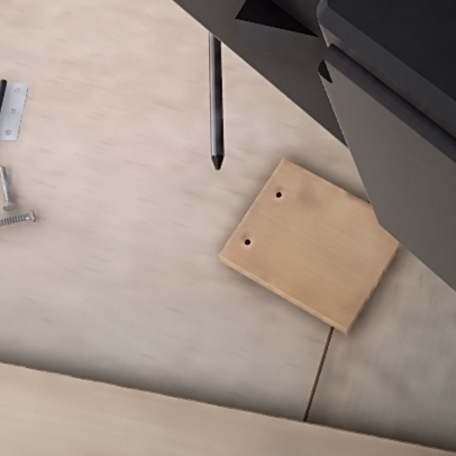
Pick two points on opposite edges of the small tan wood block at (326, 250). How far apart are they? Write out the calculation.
Real size ≈ 7.9 cm
Endpoints: (251, 206), (379, 281)
Apparent size = √((379 - 251)² + (281 - 206)²) = 148 px
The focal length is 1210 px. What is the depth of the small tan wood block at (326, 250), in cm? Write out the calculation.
Depth = focal length × real size / apparent size = 1210 × 7.9 / 148 = 64.6 cm
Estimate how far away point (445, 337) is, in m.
0.619
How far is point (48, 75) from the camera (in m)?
0.718
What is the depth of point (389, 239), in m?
0.638
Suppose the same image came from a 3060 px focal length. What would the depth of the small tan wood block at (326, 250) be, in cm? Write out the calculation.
Depth = focal length × real size / apparent size = 3060 × 7.9 / 148 = 163.3 cm
